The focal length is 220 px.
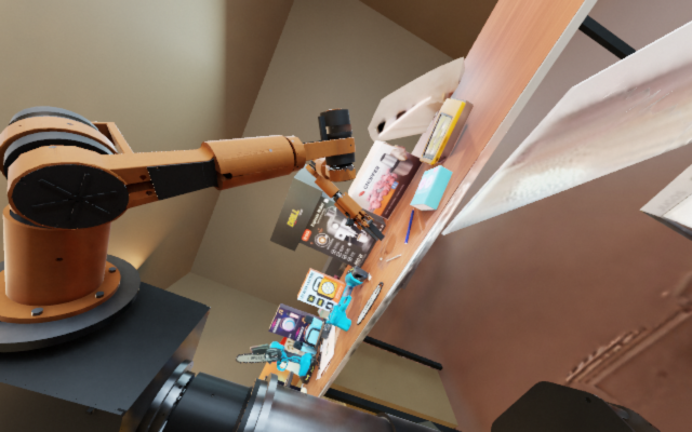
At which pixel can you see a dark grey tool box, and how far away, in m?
[298,203], 0.934 m

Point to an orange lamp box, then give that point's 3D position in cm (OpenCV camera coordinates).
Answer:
[314, 293], at (-17.0, 41.1, 116.8)

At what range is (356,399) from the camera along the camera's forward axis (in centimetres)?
114.8

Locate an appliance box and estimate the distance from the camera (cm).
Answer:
(380, 179), 94.5 cm

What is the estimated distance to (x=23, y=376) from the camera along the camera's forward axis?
25.0 centimetres

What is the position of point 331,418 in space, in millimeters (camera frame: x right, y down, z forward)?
(-28, 383, 415)

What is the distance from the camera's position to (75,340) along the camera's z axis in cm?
29.6

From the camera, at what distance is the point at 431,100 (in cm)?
100.3

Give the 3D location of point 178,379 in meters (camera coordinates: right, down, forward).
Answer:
(-0.291, 0.285, 0.382)

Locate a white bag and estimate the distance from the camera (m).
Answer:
(425, 93), 1.002 m

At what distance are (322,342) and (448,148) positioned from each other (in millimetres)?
1058

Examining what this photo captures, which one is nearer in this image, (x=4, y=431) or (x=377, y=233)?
(x=4, y=431)

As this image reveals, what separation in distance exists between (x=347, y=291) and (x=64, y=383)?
773 mm

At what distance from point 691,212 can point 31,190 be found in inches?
44.23

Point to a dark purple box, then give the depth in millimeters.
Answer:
(290, 315), 1238 millimeters

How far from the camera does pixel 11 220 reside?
23.2 cm

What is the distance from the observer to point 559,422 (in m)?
0.65

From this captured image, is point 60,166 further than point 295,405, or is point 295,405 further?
point 295,405

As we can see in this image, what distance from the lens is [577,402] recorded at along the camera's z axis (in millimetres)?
633

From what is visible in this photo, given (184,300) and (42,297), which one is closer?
(42,297)

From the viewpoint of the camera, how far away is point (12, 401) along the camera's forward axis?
250 mm

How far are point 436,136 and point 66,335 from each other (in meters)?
0.96
